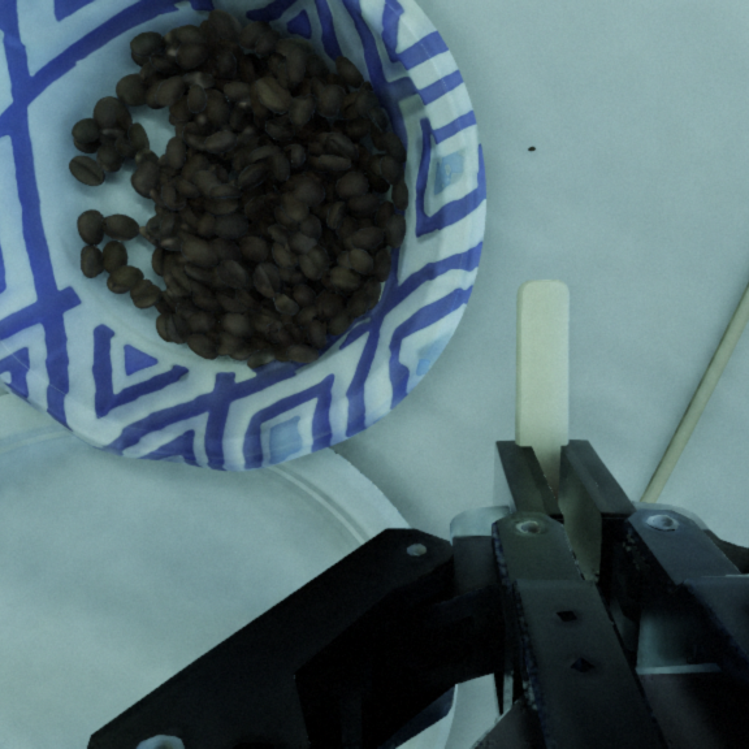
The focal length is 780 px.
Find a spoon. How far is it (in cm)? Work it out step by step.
Location: (541, 346)
Endpoints: (516, 390), (567, 391)
Size in pixels = √((567 - 516)² + (391 - 390)²) = 51 px
True size ≈ 1.1 cm
Distance from the camera = focal length · true size / size in pixels = 780 · 1.1 / 51 = 16.8 cm
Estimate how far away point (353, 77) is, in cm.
21.2
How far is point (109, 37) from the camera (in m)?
0.214
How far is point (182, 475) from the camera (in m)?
0.271
